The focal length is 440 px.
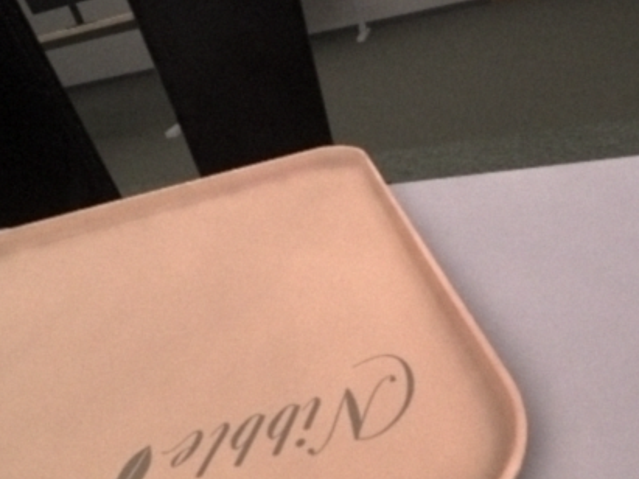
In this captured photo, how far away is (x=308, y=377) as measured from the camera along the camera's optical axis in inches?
6.44

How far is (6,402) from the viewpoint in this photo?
19.3 centimetres

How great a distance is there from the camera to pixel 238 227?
27.6cm

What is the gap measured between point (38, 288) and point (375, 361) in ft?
0.72

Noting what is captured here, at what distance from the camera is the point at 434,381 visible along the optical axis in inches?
5.84

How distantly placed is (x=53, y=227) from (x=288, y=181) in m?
0.17

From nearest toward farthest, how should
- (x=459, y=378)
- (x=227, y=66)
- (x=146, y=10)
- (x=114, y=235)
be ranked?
1. (x=459, y=378)
2. (x=114, y=235)
3. (x=146, y=10)
4. (x=227, y=66)

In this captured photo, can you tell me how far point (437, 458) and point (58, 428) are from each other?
0.464 ft

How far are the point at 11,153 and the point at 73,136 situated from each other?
0.19 metres

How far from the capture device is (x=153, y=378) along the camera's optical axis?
18.3 cm

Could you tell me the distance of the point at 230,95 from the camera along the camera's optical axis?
39.9 centimetres

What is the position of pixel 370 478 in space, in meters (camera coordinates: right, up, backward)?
(0.016, -0.069, -0.127)

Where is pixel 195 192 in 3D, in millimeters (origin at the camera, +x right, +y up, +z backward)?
(-89, 34, -327)

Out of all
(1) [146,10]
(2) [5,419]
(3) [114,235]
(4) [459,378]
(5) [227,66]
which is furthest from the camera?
(5) [227,66]

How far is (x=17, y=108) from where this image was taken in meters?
1.38

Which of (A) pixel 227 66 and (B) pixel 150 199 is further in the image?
(A) pixel 227 66

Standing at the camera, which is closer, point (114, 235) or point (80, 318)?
point (80, 318)

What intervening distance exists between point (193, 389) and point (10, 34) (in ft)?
4.66

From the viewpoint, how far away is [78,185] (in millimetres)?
1405

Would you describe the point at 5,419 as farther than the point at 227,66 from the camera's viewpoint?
No

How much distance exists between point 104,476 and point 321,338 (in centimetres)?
8.7

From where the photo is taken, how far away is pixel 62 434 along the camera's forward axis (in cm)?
17.0

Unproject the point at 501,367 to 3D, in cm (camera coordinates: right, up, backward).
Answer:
(5.6, -3.9, -13.2)
